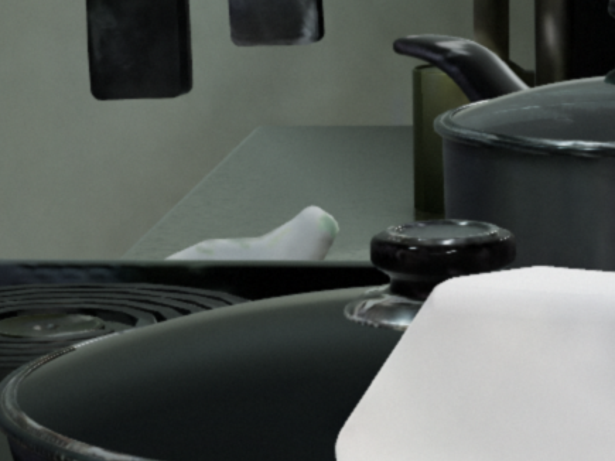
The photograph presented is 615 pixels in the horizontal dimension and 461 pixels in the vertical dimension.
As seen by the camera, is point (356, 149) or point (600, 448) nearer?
point (600, 448)

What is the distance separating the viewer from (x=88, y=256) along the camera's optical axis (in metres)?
2.56

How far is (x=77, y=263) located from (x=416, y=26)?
2.796 feet

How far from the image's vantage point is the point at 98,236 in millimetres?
2553

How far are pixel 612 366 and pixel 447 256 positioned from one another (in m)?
0.61

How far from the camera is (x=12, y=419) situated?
3.438 ft

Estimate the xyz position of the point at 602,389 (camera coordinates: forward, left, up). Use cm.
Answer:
(44.3, -3.6, -1.9)

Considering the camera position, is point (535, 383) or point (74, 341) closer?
point (535, 383)

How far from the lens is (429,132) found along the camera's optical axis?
7.013 feet

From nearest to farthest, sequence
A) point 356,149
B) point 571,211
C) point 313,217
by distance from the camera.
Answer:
point 571,211
point 313,217
point 356,149

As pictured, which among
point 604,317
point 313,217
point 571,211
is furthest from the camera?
point 313,217

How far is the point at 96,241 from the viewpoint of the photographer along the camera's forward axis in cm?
255.4

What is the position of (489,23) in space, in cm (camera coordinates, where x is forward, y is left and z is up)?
(213.9, -10.8, 12.2)

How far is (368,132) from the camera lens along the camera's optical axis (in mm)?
2482

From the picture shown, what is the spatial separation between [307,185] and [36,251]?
1.185 ft

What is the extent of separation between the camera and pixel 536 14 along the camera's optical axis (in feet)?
6.70

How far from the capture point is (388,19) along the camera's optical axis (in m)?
2.50

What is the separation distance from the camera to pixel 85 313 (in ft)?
5.14

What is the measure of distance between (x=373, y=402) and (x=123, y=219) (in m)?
2.08

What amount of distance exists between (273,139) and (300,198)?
0.25m

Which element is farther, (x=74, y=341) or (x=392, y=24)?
(x=392, y=24)

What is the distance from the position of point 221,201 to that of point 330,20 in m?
0.33

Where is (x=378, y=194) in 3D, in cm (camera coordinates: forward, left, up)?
(221.9, -4.3, 2.2)
